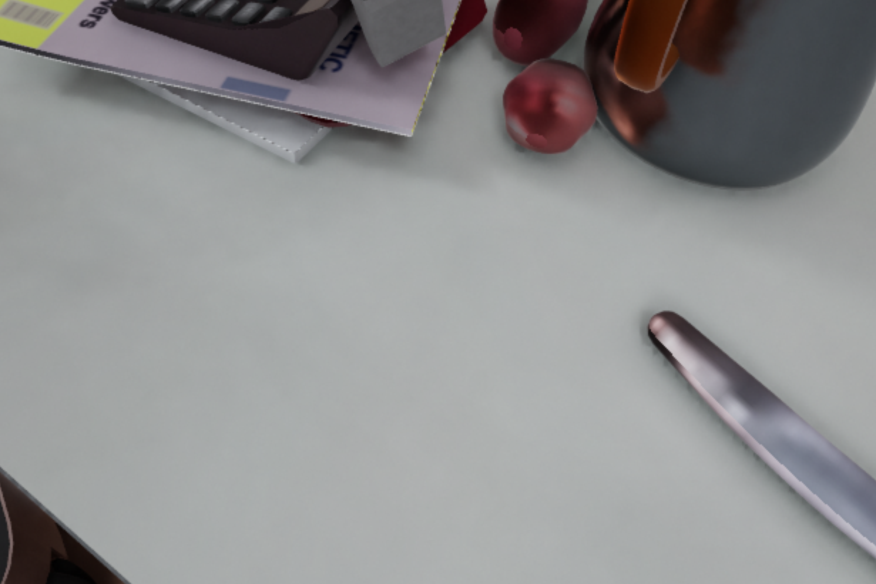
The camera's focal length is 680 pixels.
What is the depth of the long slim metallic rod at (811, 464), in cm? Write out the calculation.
Real size ≈ 2.3 cm
Opposite edges: (792, 488), (830, 443)
Size in pixels = √((830 - 792)² + (488 - 443)²) = 59 px
Depth = focal length × real size / size in pixels = 680 × 2.3 / 59 = 26.5 cm
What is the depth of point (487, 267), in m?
0.331
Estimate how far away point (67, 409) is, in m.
0.266
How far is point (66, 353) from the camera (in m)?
0.280
